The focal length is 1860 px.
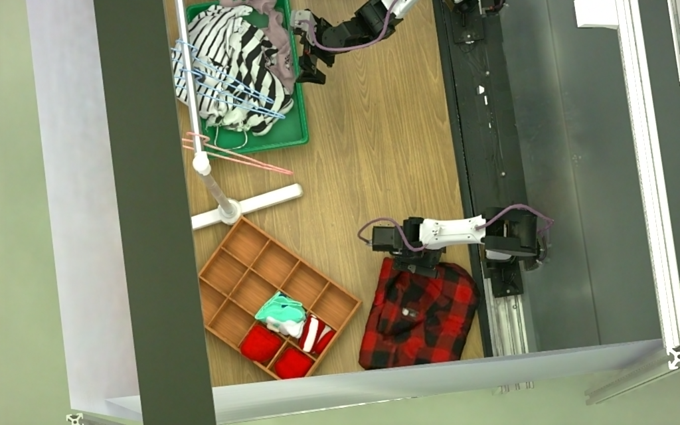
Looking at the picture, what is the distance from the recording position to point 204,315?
170.06 inches

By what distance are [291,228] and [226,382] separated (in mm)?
389

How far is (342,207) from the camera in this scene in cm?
434.3

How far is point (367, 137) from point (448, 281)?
390 millimetres

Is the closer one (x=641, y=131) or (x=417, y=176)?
(x=641, y=131)

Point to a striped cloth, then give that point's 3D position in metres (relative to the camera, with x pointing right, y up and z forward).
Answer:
(220, 26), at (-0.278, 0.432, 4.313)

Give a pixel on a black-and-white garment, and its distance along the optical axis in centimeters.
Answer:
[227,123], 435.0 centimeters

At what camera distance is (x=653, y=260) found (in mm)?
3299

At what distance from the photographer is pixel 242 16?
4.416 meters

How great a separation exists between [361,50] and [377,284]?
559 mm

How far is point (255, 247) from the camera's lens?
4.336 meters

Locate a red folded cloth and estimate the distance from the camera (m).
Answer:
[269, 345], 4.249 m

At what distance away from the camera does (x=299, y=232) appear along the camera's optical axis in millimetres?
4340

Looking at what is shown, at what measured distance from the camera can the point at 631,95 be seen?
10.960ft

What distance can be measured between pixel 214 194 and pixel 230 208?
0.205 metres

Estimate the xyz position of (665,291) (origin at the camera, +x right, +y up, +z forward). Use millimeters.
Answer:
(577, -139, 3289)

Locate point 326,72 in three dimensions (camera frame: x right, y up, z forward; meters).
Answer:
(-0.032, 0.330, 4.390)

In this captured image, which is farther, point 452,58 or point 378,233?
point 452,58

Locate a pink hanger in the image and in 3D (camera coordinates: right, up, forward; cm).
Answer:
(292, 173), at (-10.2, 8.4, 400.8)

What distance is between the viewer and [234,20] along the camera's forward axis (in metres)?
4.316
